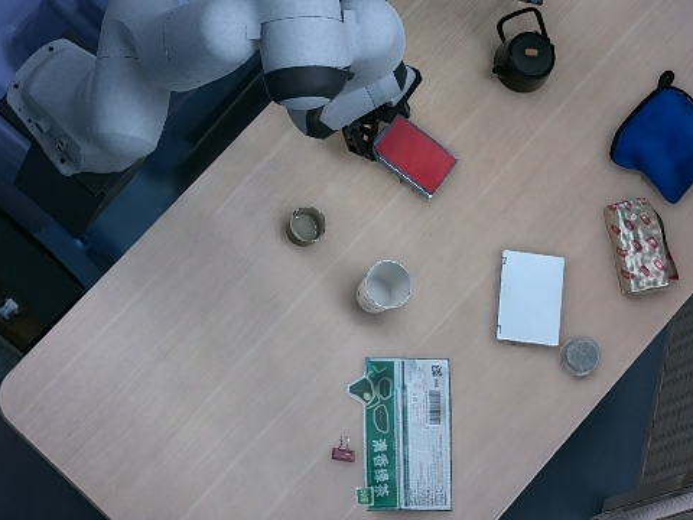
What distance is the white paper cup at (396, 282) from the camera at? A rough figure will do. 3.9 m.
What distance is the gold snack package at (628, 221) from the camera at? A rough figure will do. 4.0 m.
What distance is the red rectangular box at (402, 149) from the camera at? A rough figure will do. 4.0 m.
What distance is the blue cloth pouch at (686, 139) from the camera at? A rough figure will do. 4.1 m.
